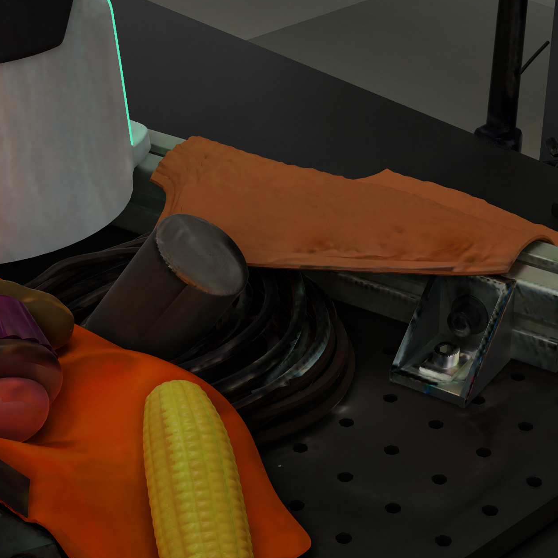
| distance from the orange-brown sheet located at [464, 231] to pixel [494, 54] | 242 mm. |
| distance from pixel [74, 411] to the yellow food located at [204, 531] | 86 mm. |
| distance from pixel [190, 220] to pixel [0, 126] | 91 mm. |
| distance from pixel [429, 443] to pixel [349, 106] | 367 mm. |
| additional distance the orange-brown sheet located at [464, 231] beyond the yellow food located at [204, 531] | 154 mm. |
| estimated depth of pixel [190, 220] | 593 mm. |
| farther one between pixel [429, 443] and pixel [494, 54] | Pixel [494, 54]. |
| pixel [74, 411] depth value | 542 mm. |
